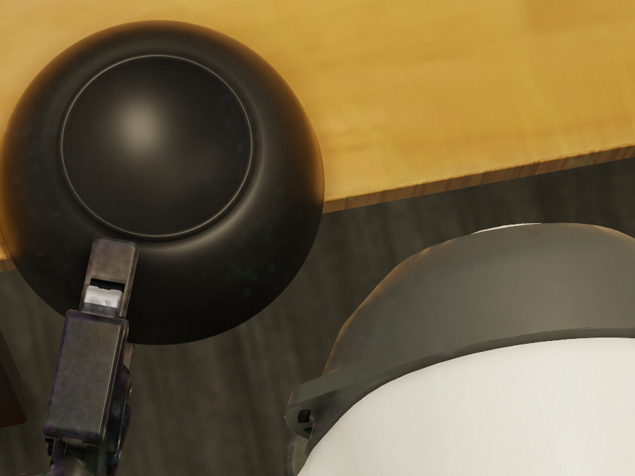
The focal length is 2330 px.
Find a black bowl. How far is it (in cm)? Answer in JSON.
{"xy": [220, 116], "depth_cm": 114.9}
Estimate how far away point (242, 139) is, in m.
1.146
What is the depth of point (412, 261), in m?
0.665
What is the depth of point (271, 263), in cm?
115.9
